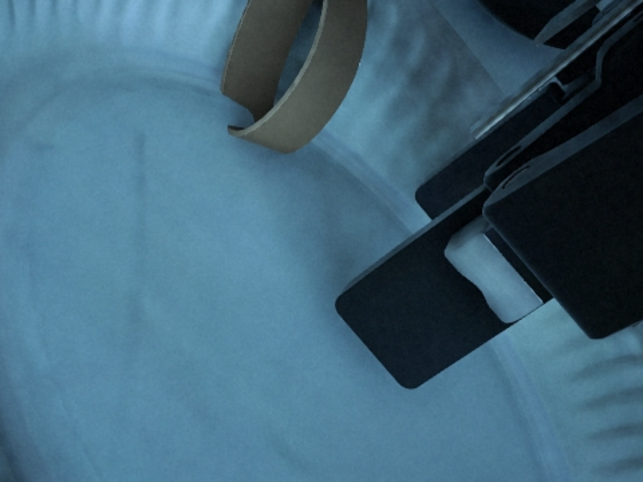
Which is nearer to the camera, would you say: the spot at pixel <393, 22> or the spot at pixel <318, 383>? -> It looks like the spot at pixel <318, 383> is nearer.
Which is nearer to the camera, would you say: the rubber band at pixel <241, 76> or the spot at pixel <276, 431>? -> It looks like the spot at pixel <276, 431> is nearer.
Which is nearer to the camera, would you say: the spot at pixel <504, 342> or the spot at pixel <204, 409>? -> It looks like the spot at pixel <204, 409> is nearer.
